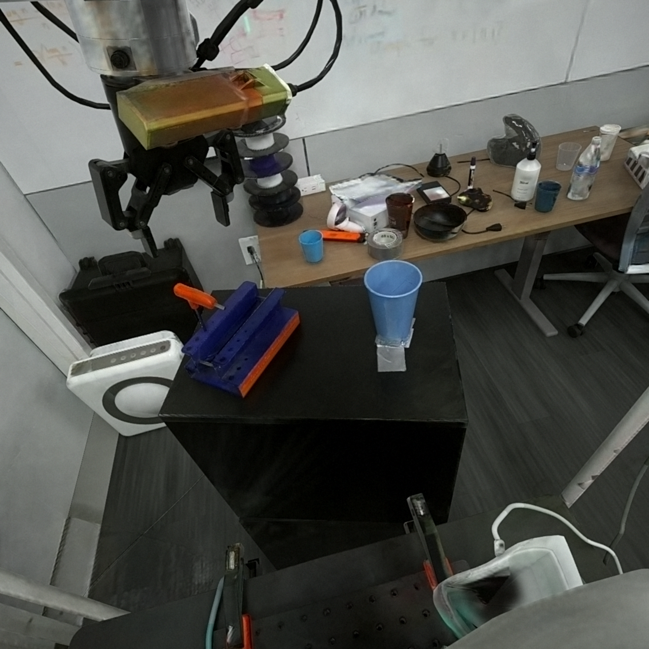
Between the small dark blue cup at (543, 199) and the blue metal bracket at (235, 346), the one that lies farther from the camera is the small dark blue cup.
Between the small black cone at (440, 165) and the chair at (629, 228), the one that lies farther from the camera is the small black cone.
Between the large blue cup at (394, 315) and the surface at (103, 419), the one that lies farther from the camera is the surface at (103, 419).
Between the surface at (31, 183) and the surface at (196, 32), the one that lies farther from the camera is the surface at (31, 183).
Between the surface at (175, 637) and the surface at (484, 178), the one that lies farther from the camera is the surface at (484, 178).
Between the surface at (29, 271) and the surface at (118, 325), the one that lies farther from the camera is the surface at (118, 325).
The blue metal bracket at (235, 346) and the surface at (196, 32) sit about 41 centimeters from each other.
